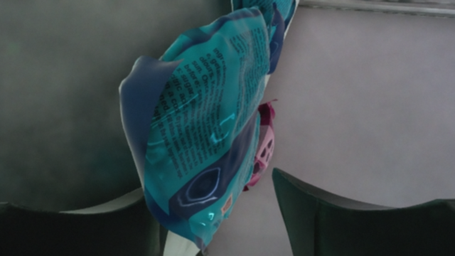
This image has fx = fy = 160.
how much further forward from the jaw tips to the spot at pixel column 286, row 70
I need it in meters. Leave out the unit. 0.351
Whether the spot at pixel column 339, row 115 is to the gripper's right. Yes
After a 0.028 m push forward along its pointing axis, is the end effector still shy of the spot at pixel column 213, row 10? Yes
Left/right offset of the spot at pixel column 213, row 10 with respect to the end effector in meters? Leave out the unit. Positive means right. -0.008
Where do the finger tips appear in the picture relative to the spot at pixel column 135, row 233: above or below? Above
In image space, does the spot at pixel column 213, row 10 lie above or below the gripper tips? Above
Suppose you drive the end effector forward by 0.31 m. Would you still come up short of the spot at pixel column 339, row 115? No
